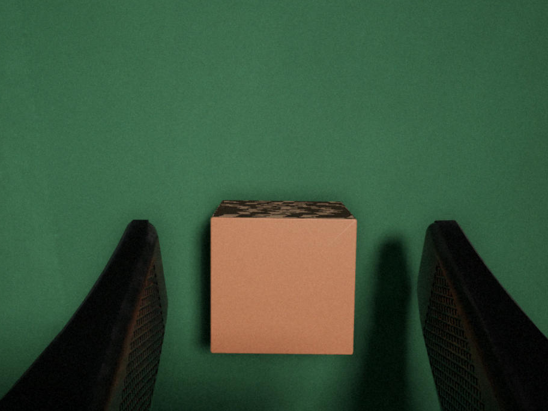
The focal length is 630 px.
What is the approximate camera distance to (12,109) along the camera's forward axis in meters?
0.158

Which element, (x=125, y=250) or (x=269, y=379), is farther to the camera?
(x=269, y=379)

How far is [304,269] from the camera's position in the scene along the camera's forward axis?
0.133 m

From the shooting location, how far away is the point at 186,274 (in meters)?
0.163

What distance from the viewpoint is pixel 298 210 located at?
0.142 m

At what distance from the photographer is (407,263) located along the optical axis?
0.535 ft

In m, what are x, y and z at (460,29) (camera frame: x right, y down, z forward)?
(0.046, -0.043, 0.155)

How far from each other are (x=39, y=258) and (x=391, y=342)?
94 mm

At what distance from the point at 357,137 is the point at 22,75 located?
85mm

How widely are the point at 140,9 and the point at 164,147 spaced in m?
0.034

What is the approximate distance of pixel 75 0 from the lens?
0.154m

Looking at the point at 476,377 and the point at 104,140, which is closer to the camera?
the point at 476,377

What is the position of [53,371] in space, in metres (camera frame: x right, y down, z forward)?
(-0.033, 0.025, 0.096)

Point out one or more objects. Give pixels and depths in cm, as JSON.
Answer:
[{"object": "cube block", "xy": [292, 255], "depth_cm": 13.2}]

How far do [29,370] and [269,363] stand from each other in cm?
8.1

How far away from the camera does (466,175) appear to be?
0.160 meters

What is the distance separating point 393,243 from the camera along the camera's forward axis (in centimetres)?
16.2

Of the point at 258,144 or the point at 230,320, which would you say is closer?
the point at 230,320
